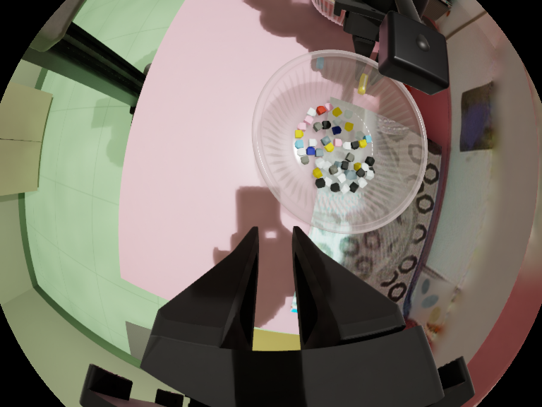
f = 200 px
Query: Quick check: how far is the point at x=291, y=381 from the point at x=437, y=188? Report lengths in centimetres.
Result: 29.6
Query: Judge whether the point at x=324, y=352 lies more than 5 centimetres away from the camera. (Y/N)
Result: N
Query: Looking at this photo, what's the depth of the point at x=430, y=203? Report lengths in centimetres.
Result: 21.1
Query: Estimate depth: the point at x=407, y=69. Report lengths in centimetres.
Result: 7.0
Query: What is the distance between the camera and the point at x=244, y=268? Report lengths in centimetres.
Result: 6.5
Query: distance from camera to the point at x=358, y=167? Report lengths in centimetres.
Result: 19.3
